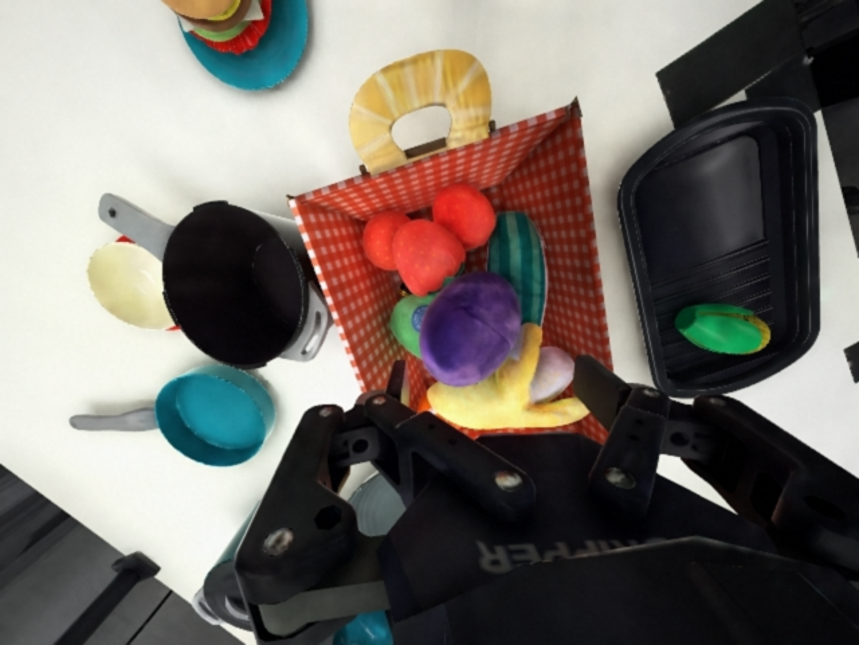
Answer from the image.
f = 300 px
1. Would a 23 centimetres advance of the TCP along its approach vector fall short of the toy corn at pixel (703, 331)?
no
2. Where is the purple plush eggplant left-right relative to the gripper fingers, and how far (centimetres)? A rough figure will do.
left 2 centimetres
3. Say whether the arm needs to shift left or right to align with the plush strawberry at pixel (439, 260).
left
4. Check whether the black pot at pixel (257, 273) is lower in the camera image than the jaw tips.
no
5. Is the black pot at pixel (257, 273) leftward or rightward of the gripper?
left
